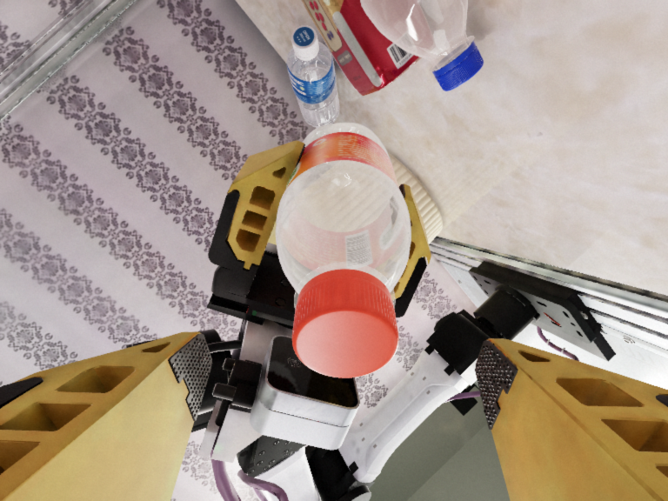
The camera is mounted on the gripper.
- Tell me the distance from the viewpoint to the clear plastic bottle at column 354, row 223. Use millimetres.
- approximately 108 mm
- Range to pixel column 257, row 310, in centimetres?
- approximately 18.5 cm
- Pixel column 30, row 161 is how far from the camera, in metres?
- approximately 0.617 m
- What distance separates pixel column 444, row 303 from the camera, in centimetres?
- approximately 83.3 cm
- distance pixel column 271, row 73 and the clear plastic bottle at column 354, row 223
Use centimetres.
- approximately 67.6 cm
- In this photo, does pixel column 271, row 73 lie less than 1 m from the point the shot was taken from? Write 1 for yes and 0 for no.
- 1
